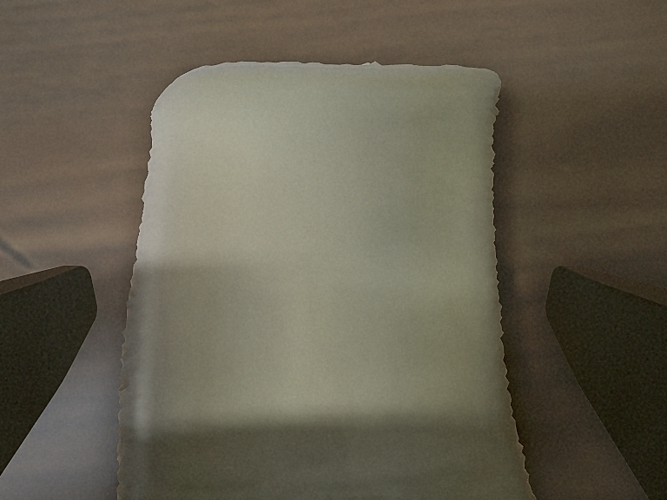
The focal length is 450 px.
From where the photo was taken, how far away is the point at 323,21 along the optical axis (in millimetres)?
116

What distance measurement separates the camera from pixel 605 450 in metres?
0.10

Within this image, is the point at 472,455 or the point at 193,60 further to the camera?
the point at 193,60

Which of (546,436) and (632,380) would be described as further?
(546,436)

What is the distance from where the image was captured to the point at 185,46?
0.376 feet

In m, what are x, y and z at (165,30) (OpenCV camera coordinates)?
(-0.043, -0.056, 0.116)

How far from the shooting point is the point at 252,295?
8.7cm

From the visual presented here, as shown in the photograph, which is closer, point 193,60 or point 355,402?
point 355,402

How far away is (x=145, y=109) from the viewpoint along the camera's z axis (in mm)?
111

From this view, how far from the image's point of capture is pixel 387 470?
3.17 inches

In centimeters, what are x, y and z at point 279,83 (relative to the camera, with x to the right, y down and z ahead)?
(-1.1, -3.5, 9.6)

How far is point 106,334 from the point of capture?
10.1 centimetres

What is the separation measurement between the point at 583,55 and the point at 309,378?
4.07 inches

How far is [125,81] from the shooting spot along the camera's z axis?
0.371ft

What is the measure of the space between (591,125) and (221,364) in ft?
0.33

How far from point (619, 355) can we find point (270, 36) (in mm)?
103

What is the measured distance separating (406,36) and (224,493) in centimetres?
11.0
